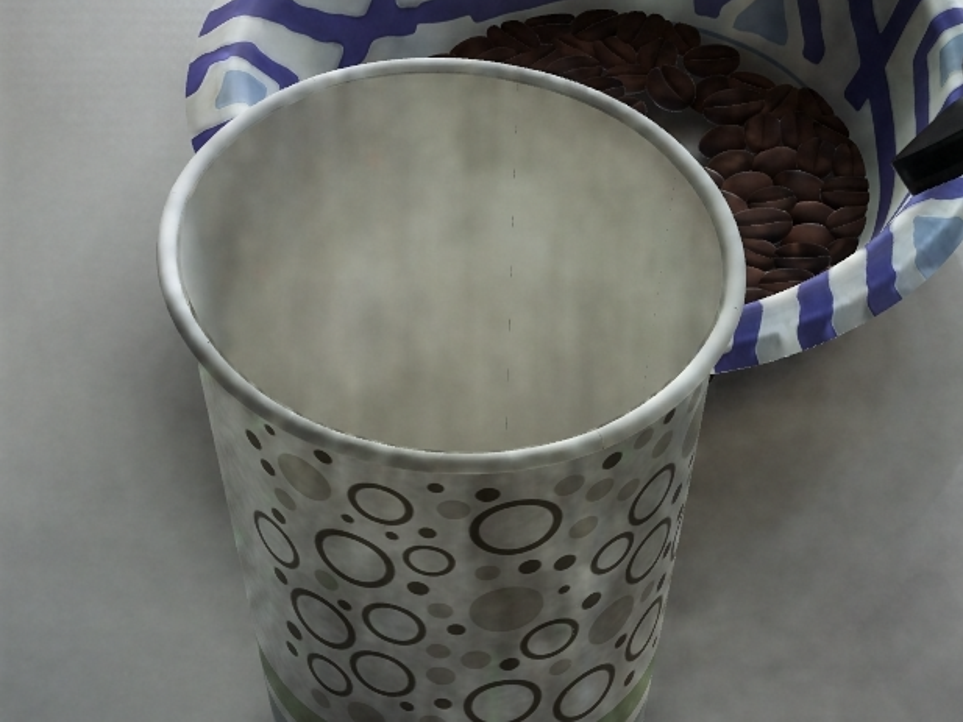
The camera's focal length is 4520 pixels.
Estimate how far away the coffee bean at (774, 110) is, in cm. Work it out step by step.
Real span ~ 2.4 cm
Edges: (704, 116), (830, 107)
Span in pixels = sqrt((830 - 704)**2 + (116 - 107)**2) = 126 px
Distance = focal length * real span / span in pixels = 4520 * 2.4 / 126 = 86.1 cm
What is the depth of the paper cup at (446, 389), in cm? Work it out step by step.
Real span ~ 7.7 cm
Edges: (202, 389), (707, 389)
Span in pixels = 707 - 202 = 505 px
Distance = focal length * real span / span in pixels = 4520 * 7.7 / 505 = 68.9 cm
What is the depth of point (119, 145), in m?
0.87
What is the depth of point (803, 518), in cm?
80.3
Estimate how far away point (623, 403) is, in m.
0.74
